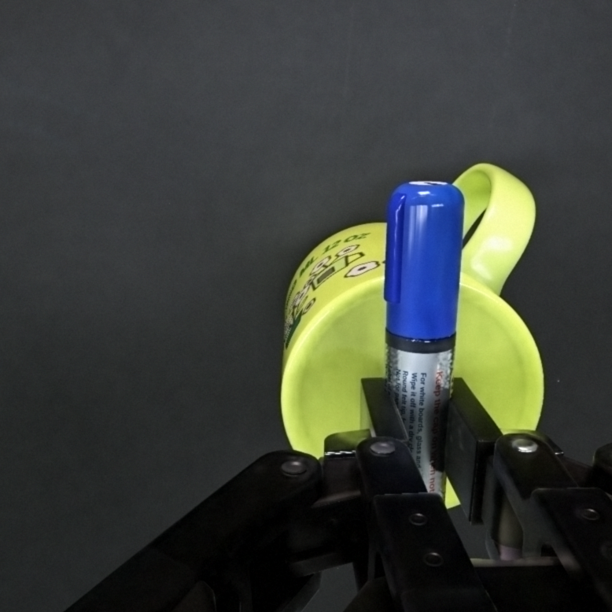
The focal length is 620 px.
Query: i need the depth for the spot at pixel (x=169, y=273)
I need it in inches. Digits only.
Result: 11.0
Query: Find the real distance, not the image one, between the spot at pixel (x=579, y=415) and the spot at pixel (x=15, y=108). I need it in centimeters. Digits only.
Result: 29.3
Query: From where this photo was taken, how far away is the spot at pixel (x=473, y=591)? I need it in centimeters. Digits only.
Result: 8.0
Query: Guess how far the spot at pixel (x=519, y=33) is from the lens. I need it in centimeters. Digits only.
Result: 25.3
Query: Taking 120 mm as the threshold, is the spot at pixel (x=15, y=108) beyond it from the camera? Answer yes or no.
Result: yes
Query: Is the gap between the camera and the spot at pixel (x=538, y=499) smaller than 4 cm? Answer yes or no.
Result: no
